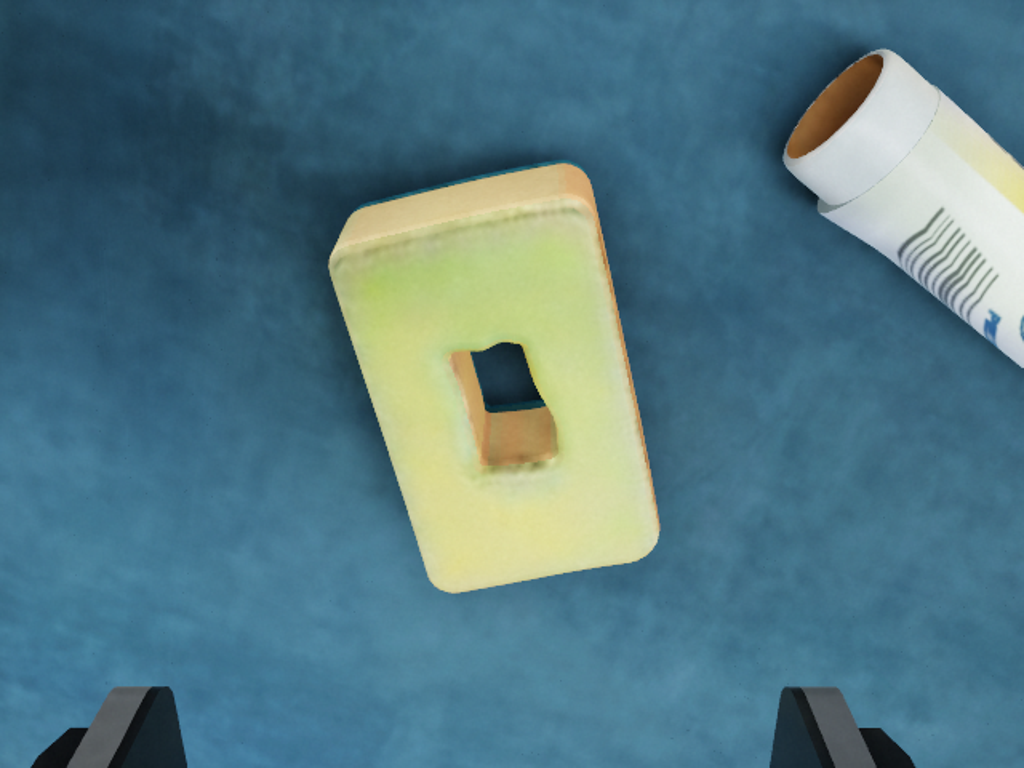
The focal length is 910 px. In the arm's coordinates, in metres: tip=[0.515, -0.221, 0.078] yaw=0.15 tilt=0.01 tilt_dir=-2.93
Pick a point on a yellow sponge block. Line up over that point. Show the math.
Yellow sponge block: at (511, 479)
Going straight down, the gripper lands at: (499, 337)
Offset right in the picture ≈ 0.004 m
Offset up in the picture ≈ -0.030 m
Picture right, in the arm's axes = (cos(yaw), sin(yaw)) = (cos(0.15), sin(0.15)) = (0.989, 0.149)
Picture up, in the arm's axes = (-sin(yaw), cos(yaw)) = (-0.149, 0.989)
Move = offset right × picture right + offset up × picture up = 0.004 × (0.989, 0.149) + (-0.030) × (-0.149, 0.989) = (0.008, -0.029) m
Target = tip + move = (0.515, -0.221) + (0.008, -0.029) = (0.523, -0.250) m
Length of the move = √(0.008² + (-0.029)²) = 0.030 m
Lined up to begin with (within 0.02 m)? 0.030 ≥ 0.02, so no
